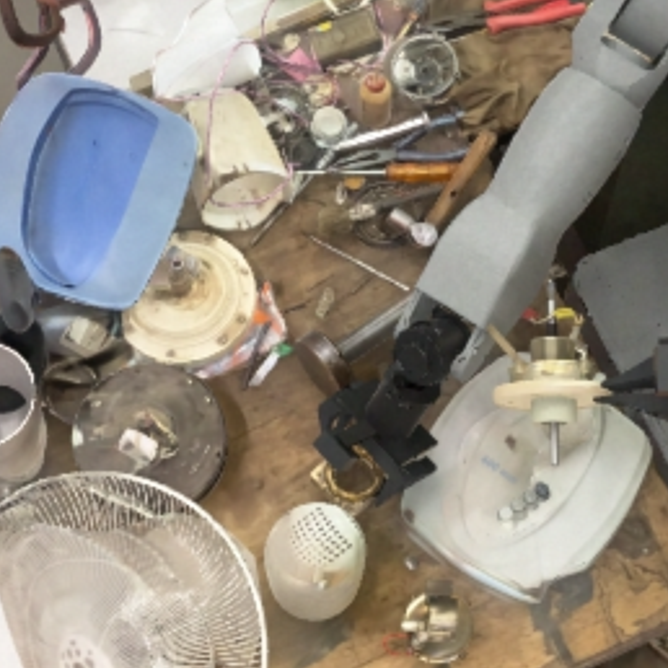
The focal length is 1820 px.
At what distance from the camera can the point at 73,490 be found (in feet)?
6.609

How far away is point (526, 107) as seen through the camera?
2257 mm

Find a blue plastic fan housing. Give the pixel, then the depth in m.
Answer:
[81,226], 2.086 m

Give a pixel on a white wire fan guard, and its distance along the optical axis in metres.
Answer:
(125, 664), 1.976 metres

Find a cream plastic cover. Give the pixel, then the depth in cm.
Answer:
[239, 161], 212.4 cm

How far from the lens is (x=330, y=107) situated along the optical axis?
225.6 centimetres

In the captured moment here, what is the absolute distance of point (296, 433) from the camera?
2.126 meters

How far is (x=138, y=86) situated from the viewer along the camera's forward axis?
2271mm

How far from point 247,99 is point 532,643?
0.727 m

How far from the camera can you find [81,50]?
240.6 cm

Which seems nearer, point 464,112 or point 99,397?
point 99,397

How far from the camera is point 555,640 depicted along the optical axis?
2.032 metres

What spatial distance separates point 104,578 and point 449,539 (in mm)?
386

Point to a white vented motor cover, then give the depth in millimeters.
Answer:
(322,565), 1918 millimeters

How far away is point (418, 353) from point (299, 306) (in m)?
0.332

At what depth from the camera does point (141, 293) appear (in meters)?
2.089

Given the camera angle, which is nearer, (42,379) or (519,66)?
(42,379)

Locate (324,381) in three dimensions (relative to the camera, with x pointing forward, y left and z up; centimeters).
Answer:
(210.0, 1.1, -5.5)

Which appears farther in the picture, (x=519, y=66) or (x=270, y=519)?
(x=519, y=66)

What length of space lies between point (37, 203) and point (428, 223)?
46.8 centimetres

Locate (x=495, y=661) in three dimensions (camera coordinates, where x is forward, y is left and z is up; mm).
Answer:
(2023, -177, -360)
